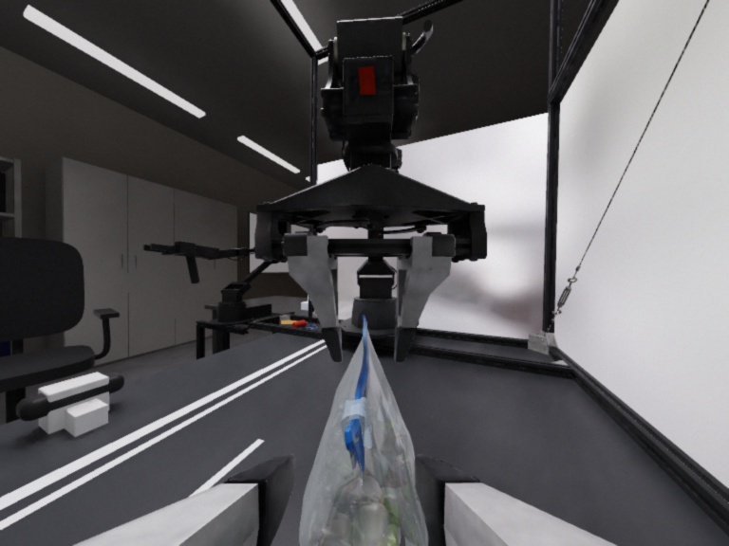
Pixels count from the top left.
[request] The surface at (601, 445) is on the left or the right of the end effector?
[reply] right
[request] How big is the sideways gap from the hand to the surface at (414, 436), and which way?
[reply] right 6.6 centimeters
[request] Going 10 centimeters along the direction the fingers point: short of the surface at (94, 422) still? (yes/no)
[reply] yes
[request] how far do I still have to push forward to be even with the surface at (601, 445)
[reply] 17.8 centimeters
[request] How much further along its pointing direction must the tool tip go to reach the level of the surface at (414, 436)?
[reply] 19.0 centimeters
[request] The surface at (94, 422) is to the right of the end effector, true? (yes/no)
[reply] no
